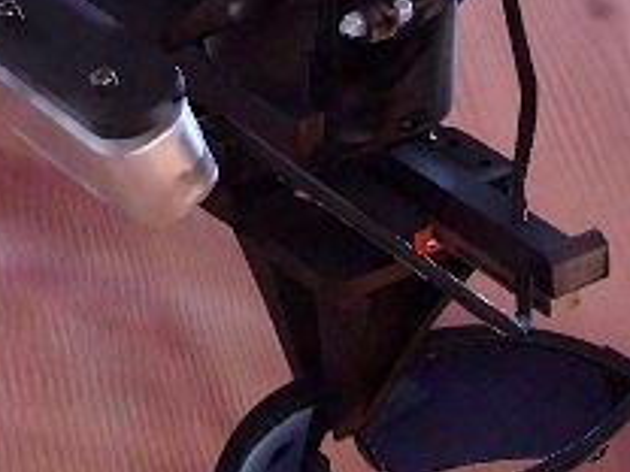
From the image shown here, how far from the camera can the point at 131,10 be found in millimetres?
495

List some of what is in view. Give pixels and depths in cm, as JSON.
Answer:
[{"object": "sunglasses", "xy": [586, 397], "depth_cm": 62.3}]

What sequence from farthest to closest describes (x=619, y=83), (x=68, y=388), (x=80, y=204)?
(x=619, y=83)
(x=80, y=204)
(x=68, y=388)

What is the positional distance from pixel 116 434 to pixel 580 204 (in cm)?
21.9

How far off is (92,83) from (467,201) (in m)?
0.094

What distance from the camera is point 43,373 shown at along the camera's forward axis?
77.7 cm

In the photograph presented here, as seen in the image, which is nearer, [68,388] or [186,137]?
[186,137]

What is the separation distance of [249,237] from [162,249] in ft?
0.861

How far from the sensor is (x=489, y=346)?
0.611 meters

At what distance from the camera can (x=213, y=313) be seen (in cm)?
80.9

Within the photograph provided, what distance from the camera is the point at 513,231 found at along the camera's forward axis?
0.507 m

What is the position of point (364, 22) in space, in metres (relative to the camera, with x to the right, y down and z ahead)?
(0.011, -0.047, 0.502)

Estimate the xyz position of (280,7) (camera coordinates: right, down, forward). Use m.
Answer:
(-0.008, -0.051, 0.513)

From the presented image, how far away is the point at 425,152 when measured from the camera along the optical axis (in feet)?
1.763

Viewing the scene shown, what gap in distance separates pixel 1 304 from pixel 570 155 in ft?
0.777

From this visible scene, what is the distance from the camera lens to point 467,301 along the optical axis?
19.08 inches

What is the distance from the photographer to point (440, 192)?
52.5 cm

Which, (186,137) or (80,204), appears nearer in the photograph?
(186,137)
